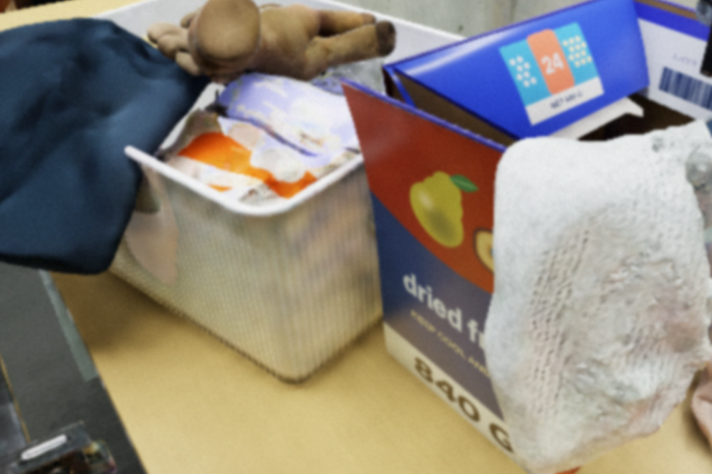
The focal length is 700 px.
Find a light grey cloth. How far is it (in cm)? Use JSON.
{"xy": [622, 250], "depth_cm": 30.5}
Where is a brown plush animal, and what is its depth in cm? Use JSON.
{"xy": [312, 33], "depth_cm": 56.7}
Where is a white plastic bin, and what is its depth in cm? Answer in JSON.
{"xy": [241, 256], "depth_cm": 44.4}
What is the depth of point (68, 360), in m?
1.50
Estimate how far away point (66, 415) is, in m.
1.38
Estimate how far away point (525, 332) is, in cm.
31.4
